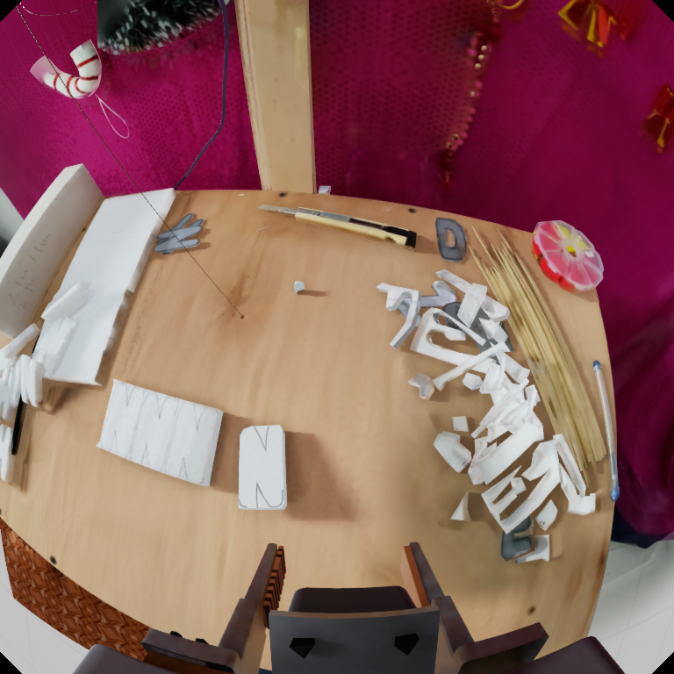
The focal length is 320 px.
Estimate the distance between the camera and the white foam block @ column 164, row 434. A rough figure will do. Reply in plain English. Answer: It's about 9 inches away.
Tell me how far it is between the white foam block @ column 164, row 434 and the white foam sheet @ column 125, row 221. A rough figure will do. Reply in plain English. Answer: That's roughly 11 inches.
What is the depth value of the point at column 250, row 7? A rough figure will do. Reply in plain English. Answer: Depth: 6 inches.
For this image, determine the depth of the point at column 250, row 507. A rough figure will do. Reply in plain English. Answer: It's about 8 inches away.
Say the depth of the white foam sheet @ column 125, row 221. A rough figure will do. Reply in plain English. Answer: 13 inches from the camera.
If I'm looking through this camera, how far away is the white foam offcut @ column 566, row 453? A rough figure will do. Reply in plain English. Answer: Its depth is about 8 inches.
